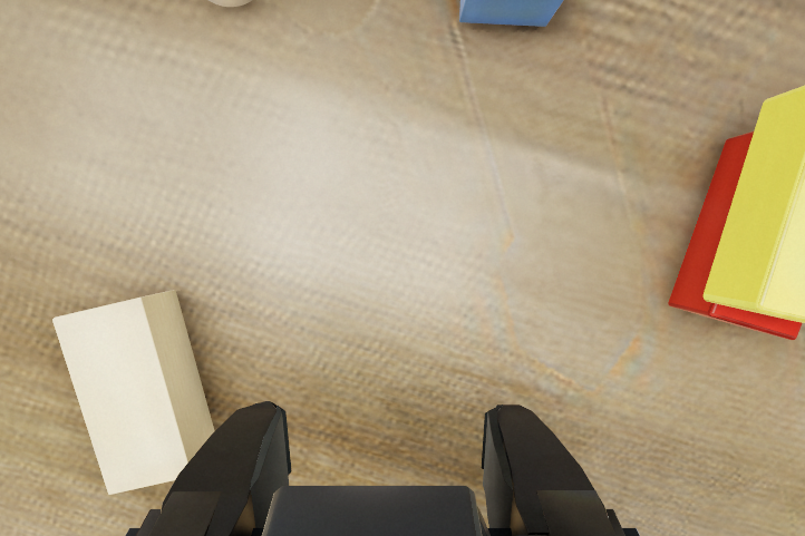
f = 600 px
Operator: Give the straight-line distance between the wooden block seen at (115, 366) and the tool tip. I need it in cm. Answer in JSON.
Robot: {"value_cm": 9.5}
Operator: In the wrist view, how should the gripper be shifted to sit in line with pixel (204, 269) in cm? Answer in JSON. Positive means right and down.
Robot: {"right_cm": -6.7, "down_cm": -2.0}
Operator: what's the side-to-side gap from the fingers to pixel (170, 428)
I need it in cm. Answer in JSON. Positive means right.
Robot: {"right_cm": -7.0}
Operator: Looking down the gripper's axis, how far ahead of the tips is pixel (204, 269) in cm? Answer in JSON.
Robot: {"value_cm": 7.5}
